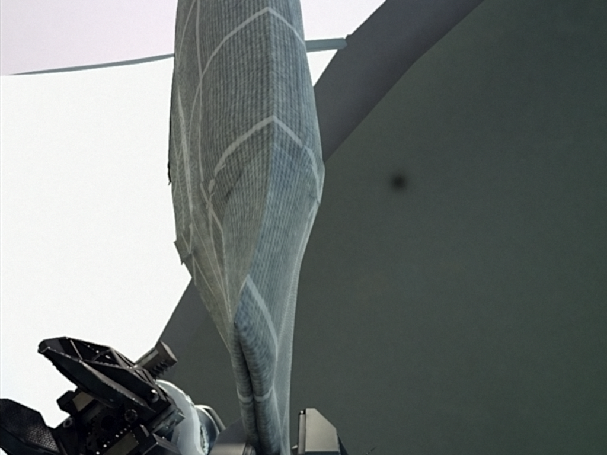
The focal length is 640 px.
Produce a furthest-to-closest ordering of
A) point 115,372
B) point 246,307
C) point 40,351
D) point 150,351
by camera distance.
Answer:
point 150,351
point 115,372
point 40,351
point 246,307

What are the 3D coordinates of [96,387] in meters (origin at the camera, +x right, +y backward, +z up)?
(-0.092, -0.283, -0.071)

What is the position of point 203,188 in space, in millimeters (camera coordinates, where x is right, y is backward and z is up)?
(-21, -136, 8)

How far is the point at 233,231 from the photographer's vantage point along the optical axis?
11.8cm

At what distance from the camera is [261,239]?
0.100 meters

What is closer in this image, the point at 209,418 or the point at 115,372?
the point at 115,372

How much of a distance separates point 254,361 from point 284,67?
0.066m

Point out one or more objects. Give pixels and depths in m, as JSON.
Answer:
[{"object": "grey plaid pouch", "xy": [216, 191], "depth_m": 0.128}]

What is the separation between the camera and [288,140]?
0.120 m

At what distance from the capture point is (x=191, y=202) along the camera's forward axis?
0.644 ft

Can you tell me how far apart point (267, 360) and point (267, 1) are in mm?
86

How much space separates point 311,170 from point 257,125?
15 mm

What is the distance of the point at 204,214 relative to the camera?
0.459 feet

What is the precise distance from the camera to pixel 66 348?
0.906ft

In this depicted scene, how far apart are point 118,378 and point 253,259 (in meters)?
0.227

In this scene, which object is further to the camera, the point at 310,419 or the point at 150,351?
the point at 150,351

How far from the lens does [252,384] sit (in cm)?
10.6

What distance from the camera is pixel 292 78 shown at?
0.135 meters
